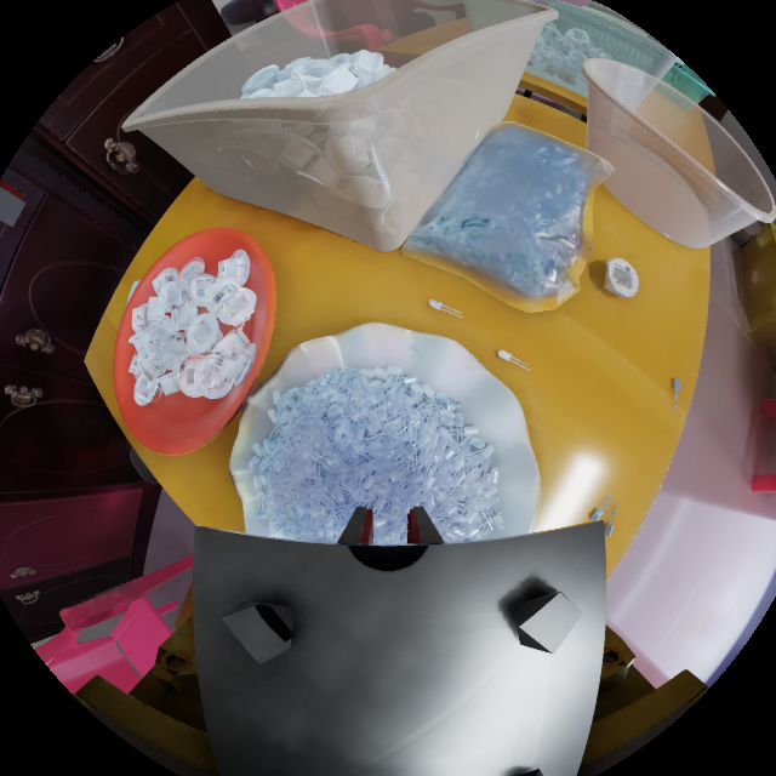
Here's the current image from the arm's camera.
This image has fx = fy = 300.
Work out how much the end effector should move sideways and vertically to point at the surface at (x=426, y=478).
Move the gripper 0.8in right and 0.8in up.
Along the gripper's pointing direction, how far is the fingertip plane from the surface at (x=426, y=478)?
Around 1.0in forward.
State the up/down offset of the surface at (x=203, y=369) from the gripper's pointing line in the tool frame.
3.3in up in the wrist view.
